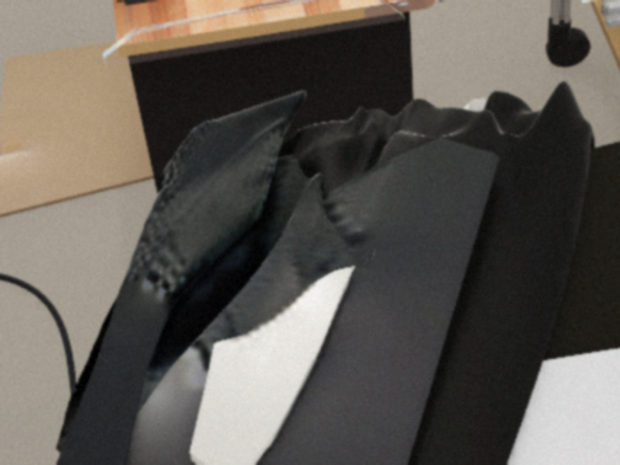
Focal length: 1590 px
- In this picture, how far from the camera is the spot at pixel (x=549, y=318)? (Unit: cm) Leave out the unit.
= 107.5
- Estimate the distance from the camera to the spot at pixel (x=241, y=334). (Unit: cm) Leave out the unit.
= 103.7
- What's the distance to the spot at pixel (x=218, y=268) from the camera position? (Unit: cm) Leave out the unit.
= 107.5
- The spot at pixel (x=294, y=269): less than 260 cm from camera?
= yep
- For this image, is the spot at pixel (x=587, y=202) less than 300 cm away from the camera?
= yep
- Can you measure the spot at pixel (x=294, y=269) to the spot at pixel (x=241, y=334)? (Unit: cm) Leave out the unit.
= 6.0
